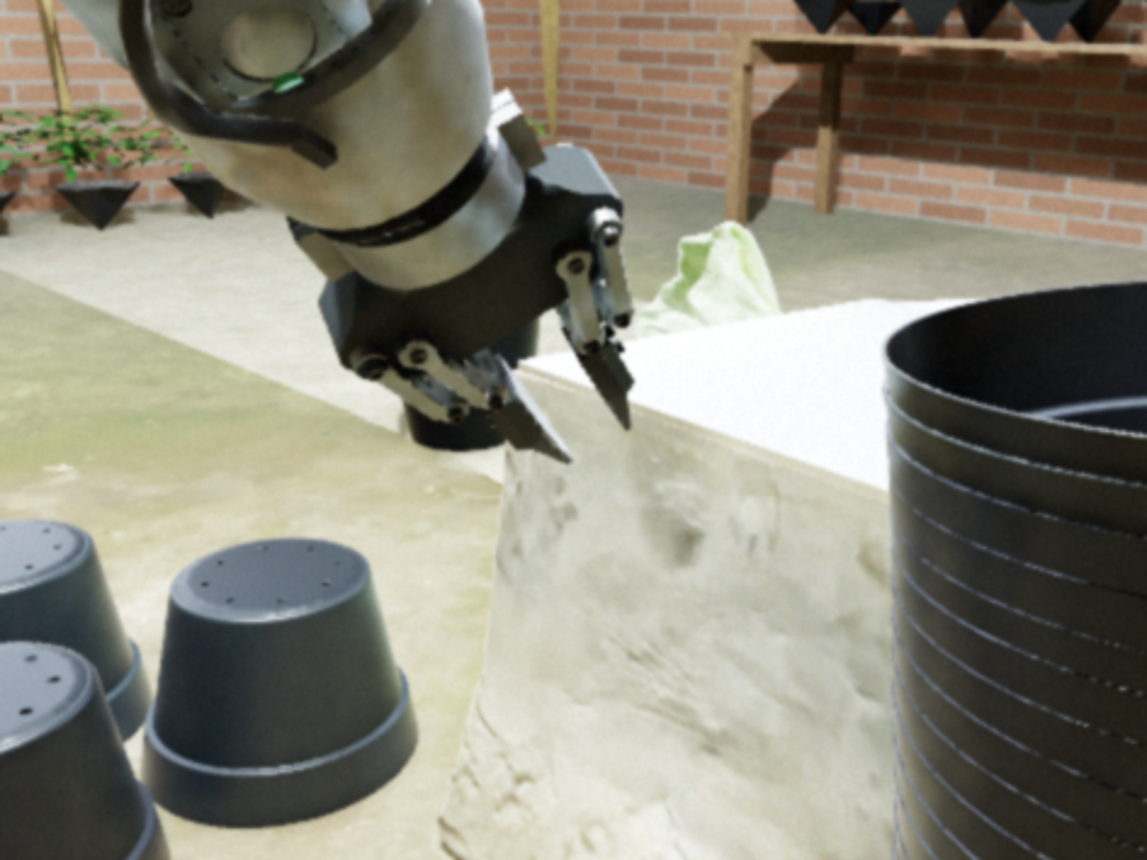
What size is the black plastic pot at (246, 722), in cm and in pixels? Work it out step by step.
Actual span ~ 23.4 cm
Edge pixels: (279, 536), (279, 825)
Span in the image = 825 - 536 = 289 px
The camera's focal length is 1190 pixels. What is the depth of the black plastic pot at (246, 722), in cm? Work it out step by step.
Distance from the camera = focal length * actual span / span in the image = 1190 * 23.4 / 289 = 96.4 cm
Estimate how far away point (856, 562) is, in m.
0.617
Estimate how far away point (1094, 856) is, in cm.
26.3
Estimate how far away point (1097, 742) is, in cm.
25.7
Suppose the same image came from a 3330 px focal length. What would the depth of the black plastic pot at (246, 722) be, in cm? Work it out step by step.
Distance from the camera = focal length * actual span / span in the image = 3330 * 23.4 / 289 = 269.6 cm
